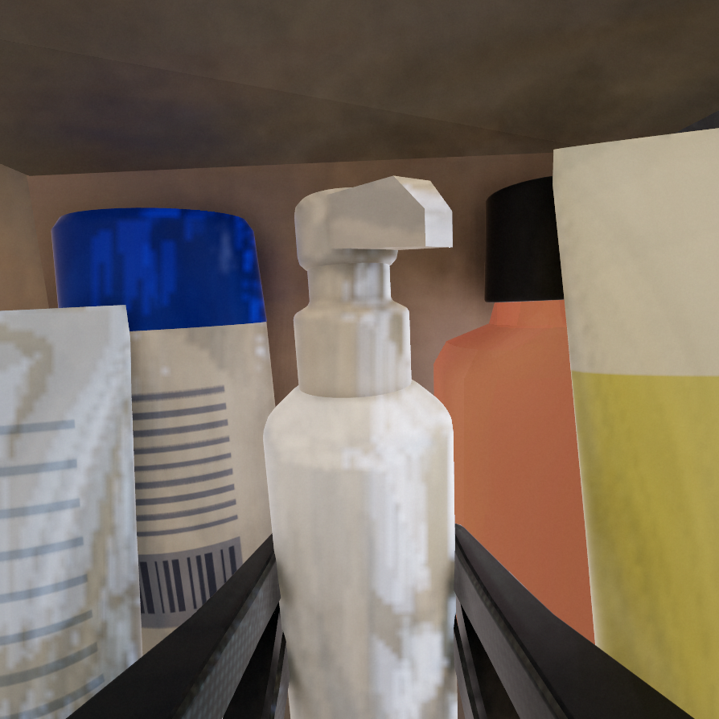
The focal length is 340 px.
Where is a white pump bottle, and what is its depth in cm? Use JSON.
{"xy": [343, 552], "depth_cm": 6.1}
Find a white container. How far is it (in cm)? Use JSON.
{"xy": [16, 517], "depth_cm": 6.4}
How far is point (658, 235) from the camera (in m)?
0.066
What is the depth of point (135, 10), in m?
0.060
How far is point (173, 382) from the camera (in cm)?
9.1
